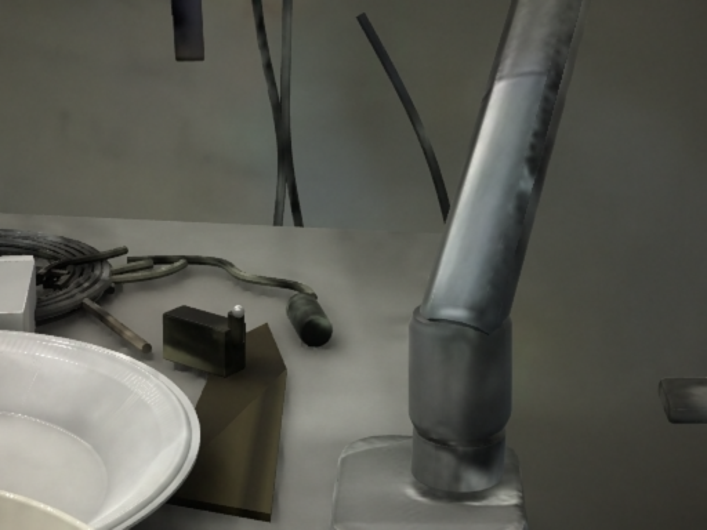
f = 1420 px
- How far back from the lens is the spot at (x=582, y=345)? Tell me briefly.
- Roughly 1.52 meters.
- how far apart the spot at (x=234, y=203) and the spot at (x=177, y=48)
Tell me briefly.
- About 0.92 meters apart.
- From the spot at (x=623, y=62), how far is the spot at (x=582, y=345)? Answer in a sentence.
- The distance is about 0.31 meters.
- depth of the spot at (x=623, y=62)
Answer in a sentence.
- I'd say 1.43 meters.
